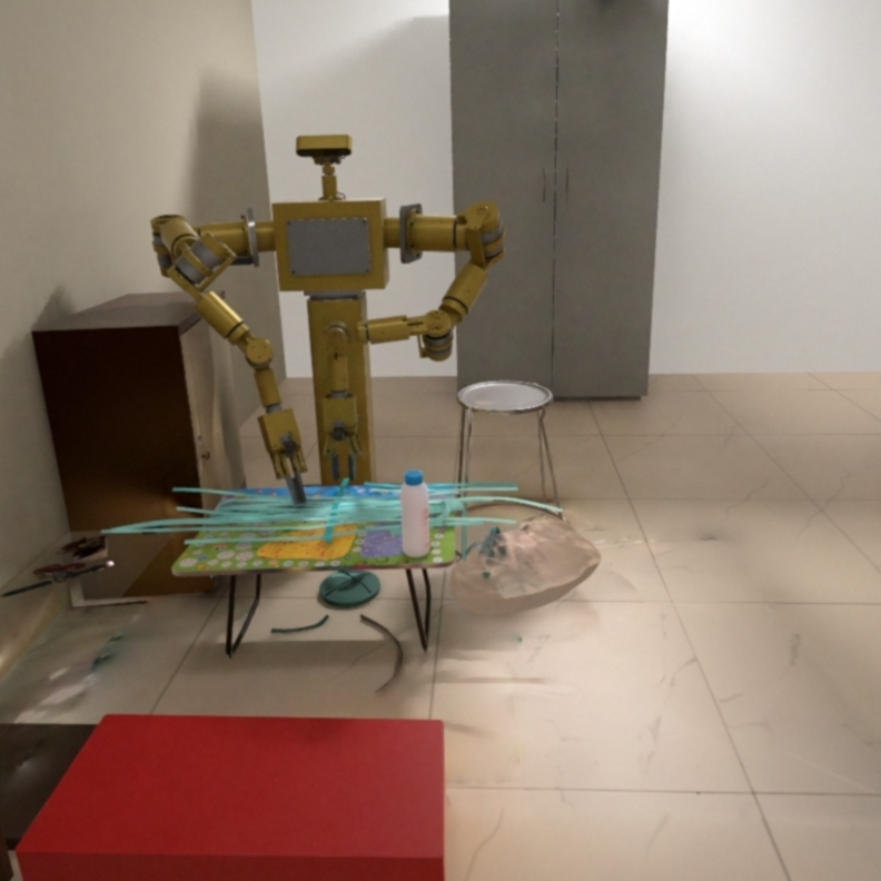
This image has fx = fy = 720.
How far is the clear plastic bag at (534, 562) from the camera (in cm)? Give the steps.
Physical size ≈ 39.5 cm
Endpoints: (450, 581), (597, 548)
Size in pixels = √((597 − 450)² + (581 − 548)²) = 151 px
Depth = focal length × physical size ÷ size in pixels = 720 × 39.5 ÷ 151 = 188.3 cm
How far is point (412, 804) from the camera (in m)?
1.134
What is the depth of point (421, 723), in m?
1.298
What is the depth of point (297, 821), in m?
1.111
